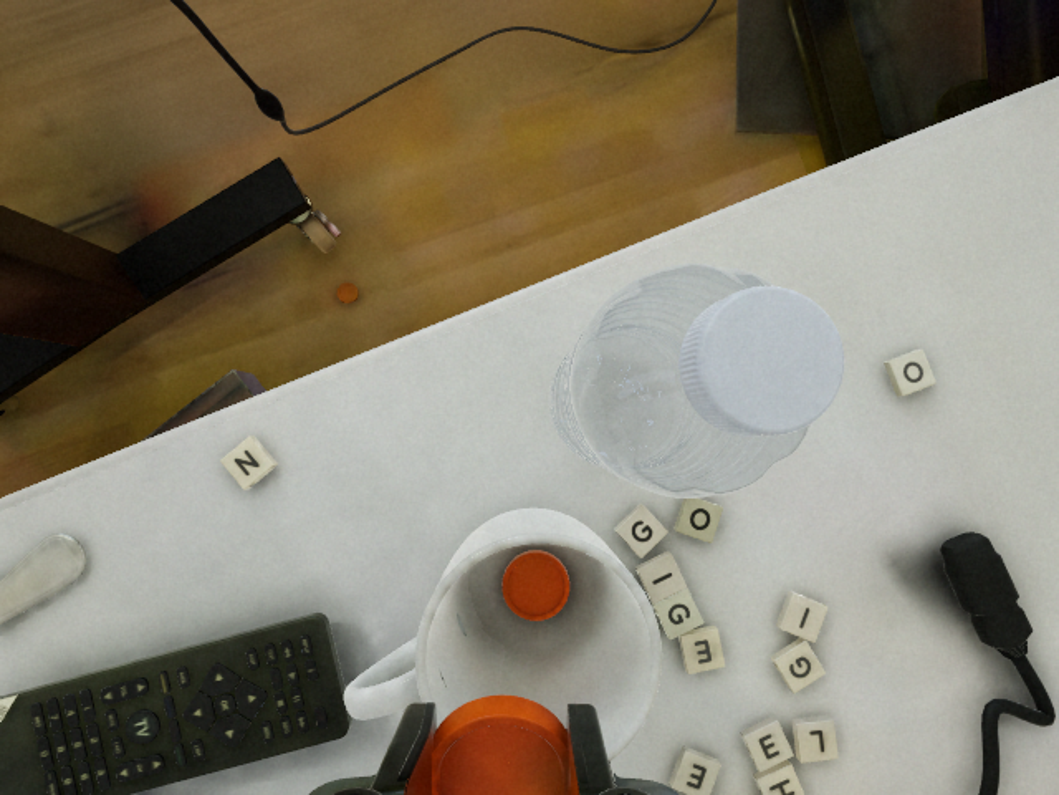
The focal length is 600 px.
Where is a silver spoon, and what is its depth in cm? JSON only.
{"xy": [62, 552], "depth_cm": 28.9}
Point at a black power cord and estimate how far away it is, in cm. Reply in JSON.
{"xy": [1003, 626], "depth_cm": 28.3}
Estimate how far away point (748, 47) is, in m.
0.94
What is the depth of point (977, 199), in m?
0.31
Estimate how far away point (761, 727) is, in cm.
29.1
